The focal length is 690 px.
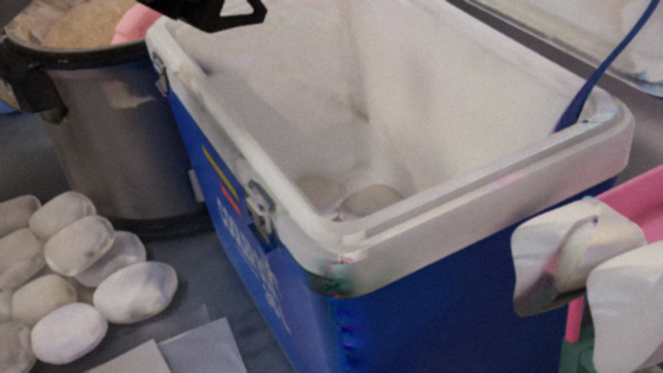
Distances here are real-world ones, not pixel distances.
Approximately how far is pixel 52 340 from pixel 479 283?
0.571 m

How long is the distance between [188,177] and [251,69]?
19.9cm

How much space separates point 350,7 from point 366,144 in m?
0.213

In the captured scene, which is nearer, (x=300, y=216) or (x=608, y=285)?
(x=608, y=285)

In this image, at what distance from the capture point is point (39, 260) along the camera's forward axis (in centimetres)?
97.7

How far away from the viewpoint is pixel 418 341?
22.90 inches

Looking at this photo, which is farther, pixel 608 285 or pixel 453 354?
pixel 453 354

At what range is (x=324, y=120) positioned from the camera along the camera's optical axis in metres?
0.993

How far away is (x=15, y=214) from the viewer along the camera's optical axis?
3.581 ft

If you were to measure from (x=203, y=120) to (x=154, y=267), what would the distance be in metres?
0.366

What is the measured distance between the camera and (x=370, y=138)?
1.024 m

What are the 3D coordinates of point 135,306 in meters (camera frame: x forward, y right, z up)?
(0.908, -0.259, -0.158)

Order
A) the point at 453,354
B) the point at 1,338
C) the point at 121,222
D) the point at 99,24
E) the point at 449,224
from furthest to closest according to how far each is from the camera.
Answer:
the point at 99,24
the point at 121,222
the point at 1,338
the point at 453,354
the point at 449,224

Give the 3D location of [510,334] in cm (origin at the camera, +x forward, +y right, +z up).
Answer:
(64.8, 16.8, -13.9)

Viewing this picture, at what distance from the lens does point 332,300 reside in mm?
518

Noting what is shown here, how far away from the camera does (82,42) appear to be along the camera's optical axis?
109.5 cm

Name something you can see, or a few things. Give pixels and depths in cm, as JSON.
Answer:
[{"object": "wrapped rice cake", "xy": [68, 253], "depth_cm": 94.3}]

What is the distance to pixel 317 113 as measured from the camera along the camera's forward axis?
0.982 meters
